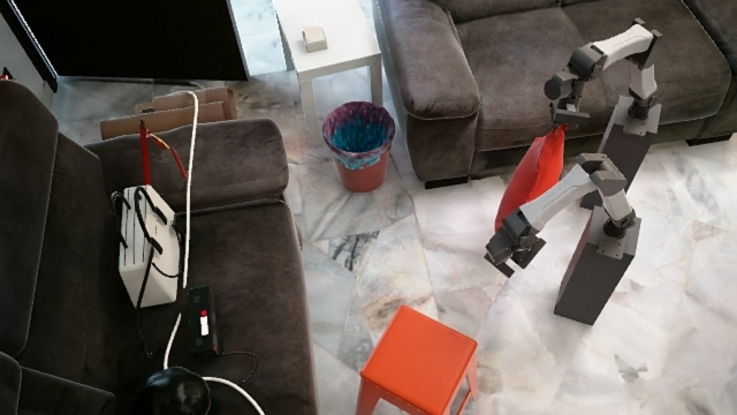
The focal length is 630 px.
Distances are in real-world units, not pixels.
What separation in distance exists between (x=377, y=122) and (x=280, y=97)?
2.081 feet

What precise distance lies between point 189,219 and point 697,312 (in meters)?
1.803

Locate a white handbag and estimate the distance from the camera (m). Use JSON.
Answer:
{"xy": [159, 259], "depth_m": 1.799}

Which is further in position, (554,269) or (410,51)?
(554,269)

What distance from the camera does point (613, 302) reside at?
2.297m

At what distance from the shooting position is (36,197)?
164.1 centimetres

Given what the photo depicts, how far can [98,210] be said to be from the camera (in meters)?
1.917

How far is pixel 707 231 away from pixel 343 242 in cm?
142.0

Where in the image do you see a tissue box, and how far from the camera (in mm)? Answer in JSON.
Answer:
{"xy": [314, 40], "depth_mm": 2429}

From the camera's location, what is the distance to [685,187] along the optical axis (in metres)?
2.574

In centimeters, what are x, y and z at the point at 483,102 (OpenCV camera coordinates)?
(41.3, -38.0, 227.2)

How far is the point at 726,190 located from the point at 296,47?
1825 mm

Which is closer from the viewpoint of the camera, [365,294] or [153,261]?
[153,261]

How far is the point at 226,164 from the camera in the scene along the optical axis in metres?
2.009

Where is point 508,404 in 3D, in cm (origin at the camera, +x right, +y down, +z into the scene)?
(46.8, 65.6, 210.4)

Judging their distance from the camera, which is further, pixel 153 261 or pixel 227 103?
pixel 227 103

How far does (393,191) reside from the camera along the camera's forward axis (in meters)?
2.622

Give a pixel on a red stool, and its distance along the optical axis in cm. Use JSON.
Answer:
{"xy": [419, 347], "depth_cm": 174.5}

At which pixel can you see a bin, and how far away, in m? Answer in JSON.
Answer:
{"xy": [363, 183], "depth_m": 2.562}

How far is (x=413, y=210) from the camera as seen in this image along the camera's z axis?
8.414 ft

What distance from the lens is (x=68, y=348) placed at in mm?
1615
